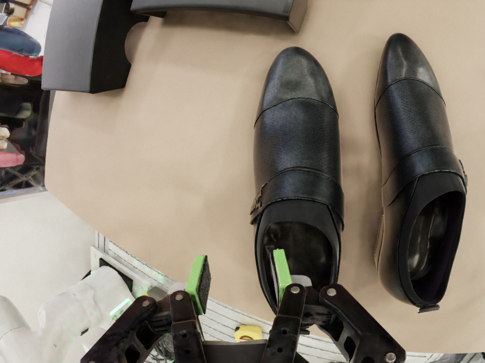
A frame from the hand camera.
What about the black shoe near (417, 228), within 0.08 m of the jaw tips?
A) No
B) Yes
A)
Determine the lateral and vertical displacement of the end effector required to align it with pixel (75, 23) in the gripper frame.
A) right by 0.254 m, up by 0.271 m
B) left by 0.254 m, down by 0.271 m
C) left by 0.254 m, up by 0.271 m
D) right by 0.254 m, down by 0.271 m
C)
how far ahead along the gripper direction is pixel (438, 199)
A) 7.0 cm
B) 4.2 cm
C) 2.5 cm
C)
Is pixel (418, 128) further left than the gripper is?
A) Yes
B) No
B)
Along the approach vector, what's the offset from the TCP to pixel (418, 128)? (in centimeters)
1.4 cm.
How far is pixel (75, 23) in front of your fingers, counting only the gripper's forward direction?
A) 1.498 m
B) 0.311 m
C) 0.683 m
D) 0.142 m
D)
